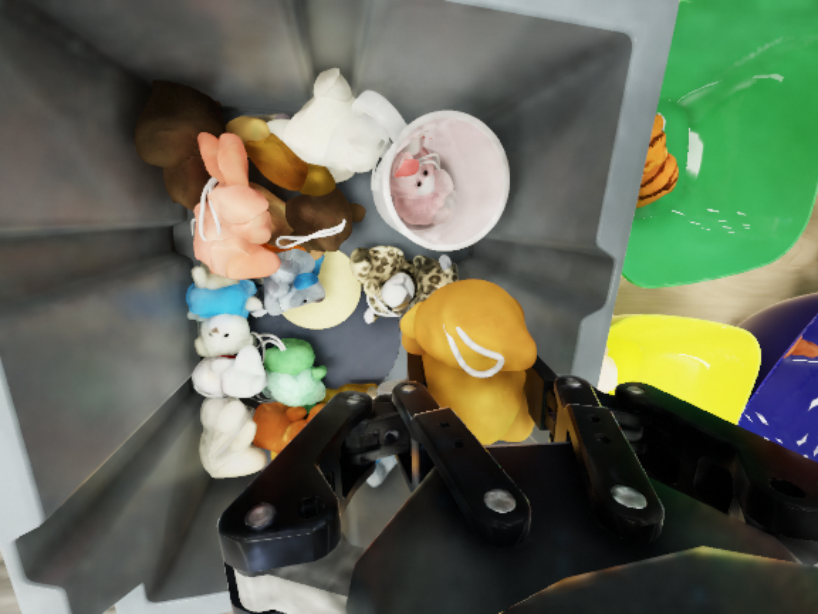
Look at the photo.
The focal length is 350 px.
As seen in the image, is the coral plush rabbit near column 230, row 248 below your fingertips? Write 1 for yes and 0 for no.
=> 0
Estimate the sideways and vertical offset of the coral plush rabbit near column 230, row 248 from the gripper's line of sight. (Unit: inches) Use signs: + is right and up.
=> (-5.0, +2.0)
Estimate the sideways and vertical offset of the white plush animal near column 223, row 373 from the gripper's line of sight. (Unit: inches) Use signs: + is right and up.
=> (-6.5, -1.8)
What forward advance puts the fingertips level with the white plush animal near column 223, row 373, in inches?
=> 3.7
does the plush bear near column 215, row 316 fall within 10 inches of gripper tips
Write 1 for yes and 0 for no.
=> 1
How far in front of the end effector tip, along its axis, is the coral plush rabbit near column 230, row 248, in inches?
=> 1.9
